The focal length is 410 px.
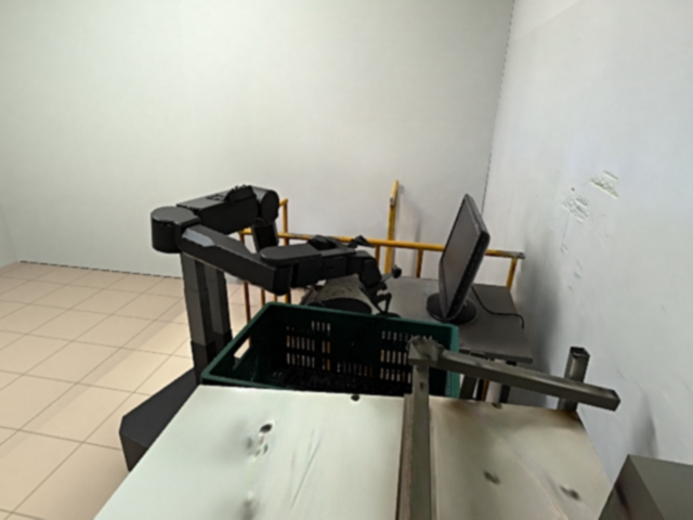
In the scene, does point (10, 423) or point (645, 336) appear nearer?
point (645, 336)

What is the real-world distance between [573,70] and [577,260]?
0.619 metres

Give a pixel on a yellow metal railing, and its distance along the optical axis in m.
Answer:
(426, 247), 1.720 m

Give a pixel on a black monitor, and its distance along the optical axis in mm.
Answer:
[460,244], 1383 mm

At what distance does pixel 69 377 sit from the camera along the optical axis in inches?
89.72

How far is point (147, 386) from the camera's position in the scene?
7.301ft

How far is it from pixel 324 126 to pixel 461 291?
77.00 inches

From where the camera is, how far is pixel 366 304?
59.13 inches

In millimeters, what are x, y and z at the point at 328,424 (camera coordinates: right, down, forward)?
(-32, 294, 739)

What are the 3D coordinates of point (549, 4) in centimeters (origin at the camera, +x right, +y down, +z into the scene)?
(79.8, -100.2, 161.8)

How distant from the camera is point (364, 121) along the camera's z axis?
9.074ft

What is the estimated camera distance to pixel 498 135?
2458 mm

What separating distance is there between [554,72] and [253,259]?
1.256 metres

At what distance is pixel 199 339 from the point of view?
156.5cm

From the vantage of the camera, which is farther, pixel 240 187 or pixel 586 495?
pixel 240 187

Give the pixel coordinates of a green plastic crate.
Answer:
(265, 351)

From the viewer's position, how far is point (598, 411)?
91.3 centimetres

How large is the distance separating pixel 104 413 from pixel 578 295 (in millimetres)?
2147

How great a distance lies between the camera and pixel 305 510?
58.5 centimetres

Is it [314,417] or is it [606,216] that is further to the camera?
[606,216]
